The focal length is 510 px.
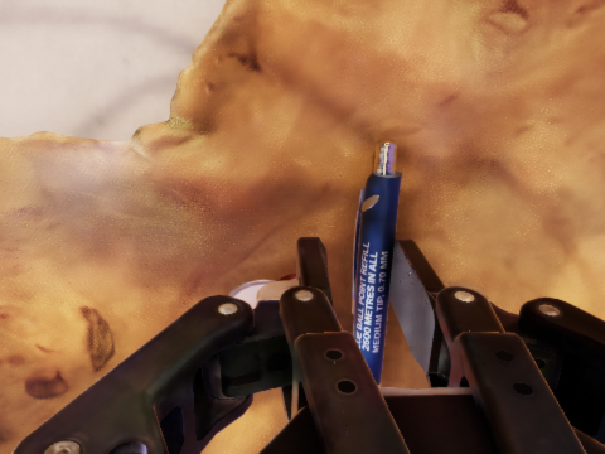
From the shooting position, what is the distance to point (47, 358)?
0.168 metres

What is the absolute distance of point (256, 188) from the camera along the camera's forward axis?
0.518ft

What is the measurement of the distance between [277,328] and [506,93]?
0.298 ft

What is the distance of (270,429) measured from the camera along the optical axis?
8.18 inches

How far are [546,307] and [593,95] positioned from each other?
6.2cm

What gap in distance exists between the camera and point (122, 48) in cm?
16.5

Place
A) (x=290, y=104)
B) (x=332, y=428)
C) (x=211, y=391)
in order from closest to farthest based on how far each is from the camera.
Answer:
(x=332, y=428)
(x=211, y=391)
(x=290, y=104)

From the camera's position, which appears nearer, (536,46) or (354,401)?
(354,401)

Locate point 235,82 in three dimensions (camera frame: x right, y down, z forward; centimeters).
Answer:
(-1.7, -3.7, 13.0)

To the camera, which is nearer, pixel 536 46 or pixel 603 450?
pixel 603 450

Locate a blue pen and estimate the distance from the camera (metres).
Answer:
[378, 269], 0.168 metres

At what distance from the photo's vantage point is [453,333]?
111mm

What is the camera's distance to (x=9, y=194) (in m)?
0.138

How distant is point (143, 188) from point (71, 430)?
77 millimetres

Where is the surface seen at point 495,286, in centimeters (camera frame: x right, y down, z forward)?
(7.1, 2.2, 19.0)

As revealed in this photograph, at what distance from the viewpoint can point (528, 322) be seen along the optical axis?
0.393 ft

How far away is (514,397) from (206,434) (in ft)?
0.209

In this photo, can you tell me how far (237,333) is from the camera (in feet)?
0.366
